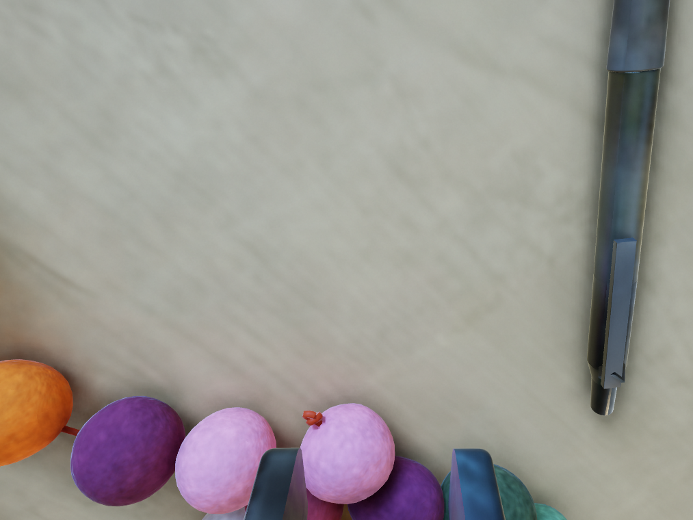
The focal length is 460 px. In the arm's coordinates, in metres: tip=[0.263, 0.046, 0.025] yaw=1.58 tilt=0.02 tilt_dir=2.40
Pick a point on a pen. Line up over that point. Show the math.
Pen: pixel (630, 59)
Going straight down, the gripper lands at: (381, 357)
Offset right in the image: about 0.050 m
Offset up in the image: about 0.081 m
Image right, in the arm's axes = (cos(yaw), sin(yaw)) = (cos(1.58), sin(1.58)) = (-0.009, 1.000)
Image up, in the arm's axes = (-sin(yaw), cos(yaw)) = (-1.000, -0.009)
Move = offset right * image right + offset up * image up = 0.050 * (-0.009, 1.000) + 0.081 * (-1.000, -0.009) = (-0.081, 0.049) m
Target = tip + move = (0.263, 0.046) + (-0.081, 0.049) = (0.182, 0.095) m
Length of the move = sqrt((-0.081)^2 + 0.049^2) = 0.095 m
Lined up before moving (within 0.02 m)? 0.095 >= 0.02, so no
